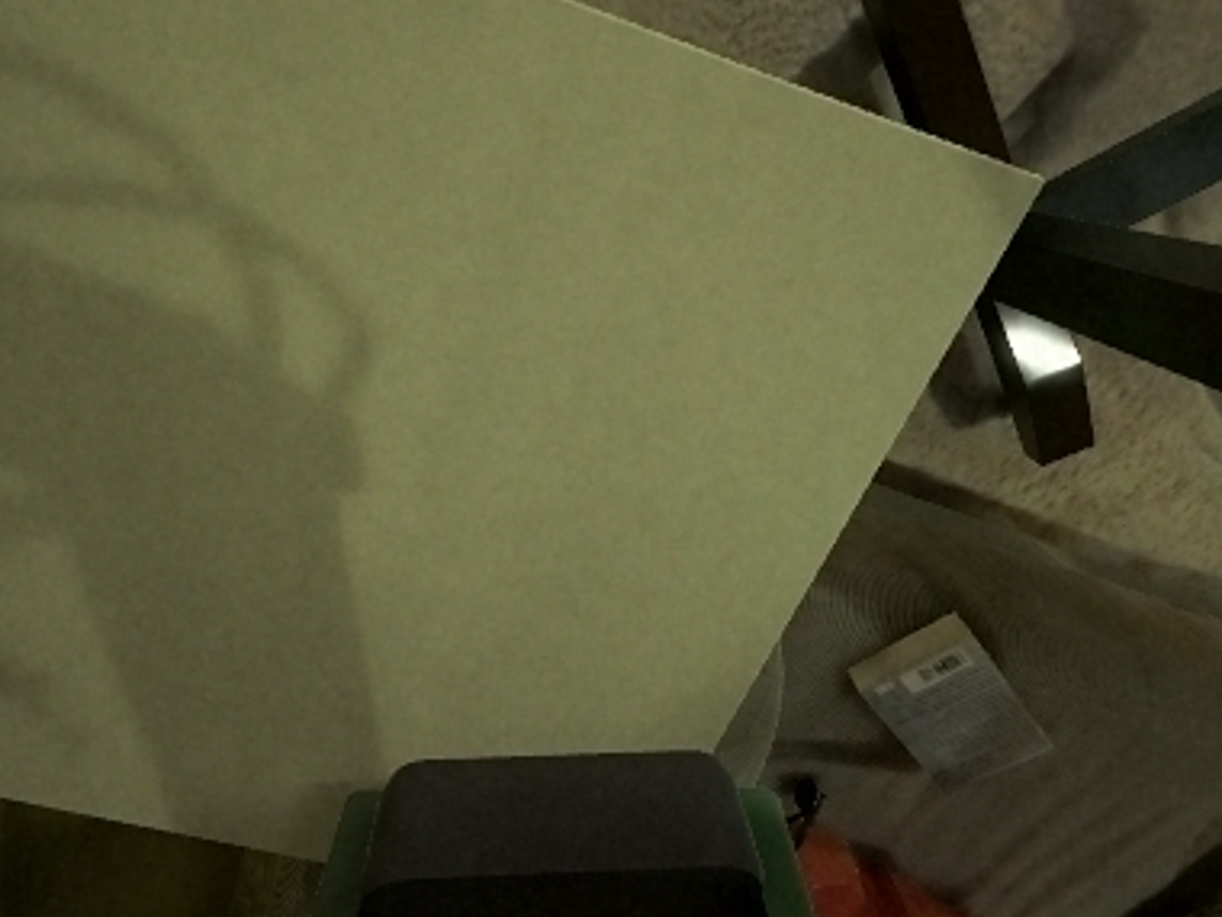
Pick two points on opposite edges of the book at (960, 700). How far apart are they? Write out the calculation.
Real size ≈ 10.7 cm
Edges: (903, 743), (999, 673)
Apparent size = √((999 - 903)² + (743 - 673)²) = 119 px
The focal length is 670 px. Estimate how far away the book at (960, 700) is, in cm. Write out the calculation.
Distance from the camera = focal length × real size / apparent size = 670 × 10.7 / 119 = 60.2 cm
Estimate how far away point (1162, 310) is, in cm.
51.1
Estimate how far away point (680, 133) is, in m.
0.131
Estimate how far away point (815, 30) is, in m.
0.761
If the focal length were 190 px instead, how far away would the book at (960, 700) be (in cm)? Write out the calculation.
Distance from the camera = focal length × real size / apparent size = 190 × 10.7 / 119 = 17.1 cm
